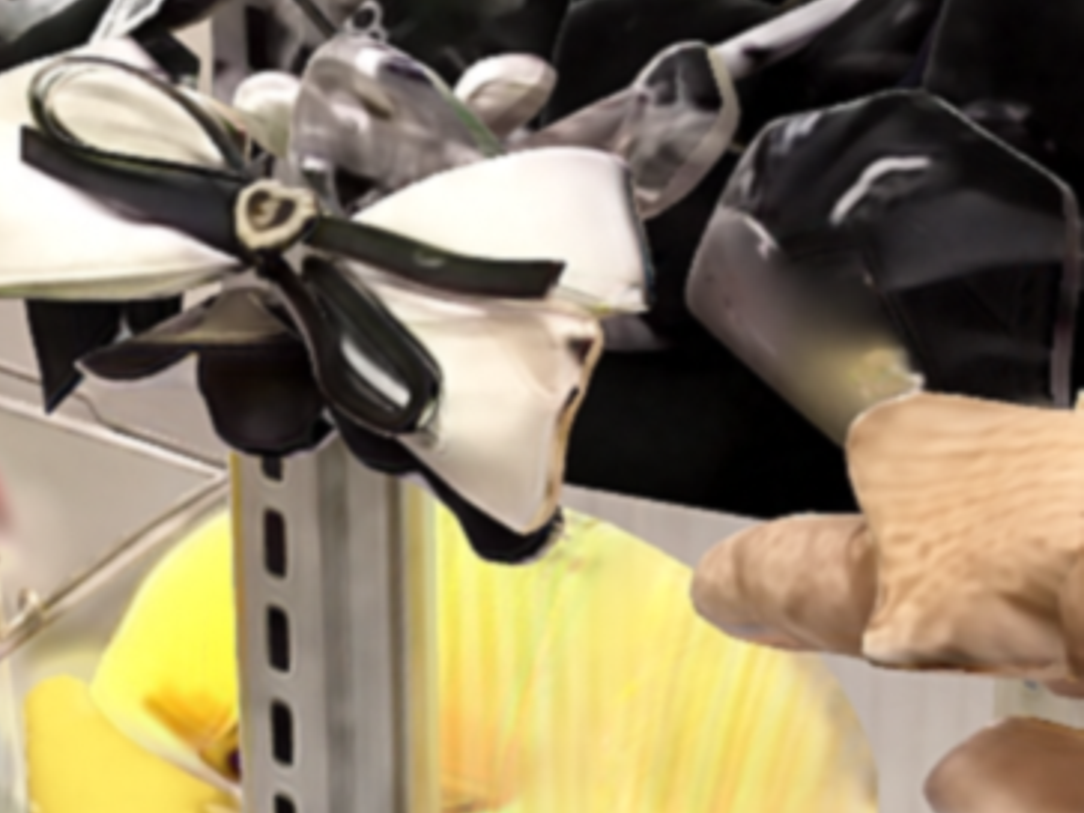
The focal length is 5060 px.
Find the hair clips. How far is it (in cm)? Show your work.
Pixel: (975, 533)
Opposite edges: (886, 401), (886, 669)
Size in the image = 669 − 401 = 268 px
True size ≈ 3.3 cm
Depth = focal length × true size ÷ size in the image = 5060 × 3.3 ÷ 268 = 62.3 cm
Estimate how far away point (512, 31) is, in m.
0.778
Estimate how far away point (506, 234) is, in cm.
63.9
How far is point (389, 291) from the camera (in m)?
0.645
